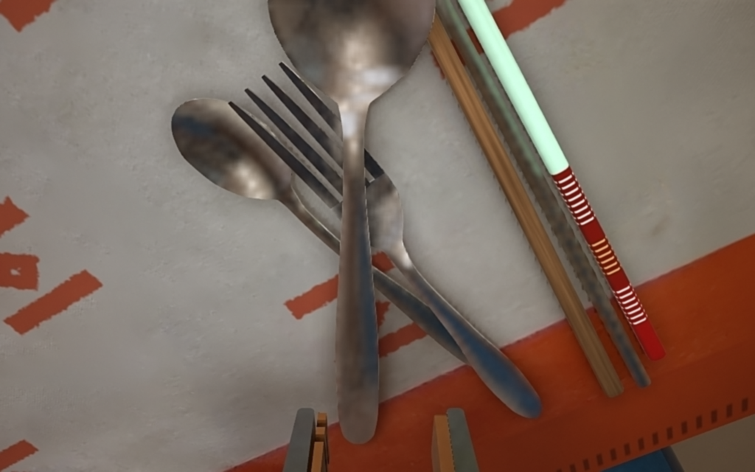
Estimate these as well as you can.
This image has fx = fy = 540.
the small steel teaspoon near (207, 144) lateral offset from the gripper axis (mm)	51 to the left
gripper line to the large steel spoon near (359, 69), vertical (wrist cam) (mm)	72 up
wrist-cam gripper alignment to the steel chopstick near (522, 154) (mm)	42 to the right, then 48 up
gap fingertips the brown wooden chopstick near (571, 299) (mm)	87
lateral correction for the metal utensil near (524, 394)	right
side offset from the fingertips to the large steel spoon near (359, 69) (mm)	6 to the left
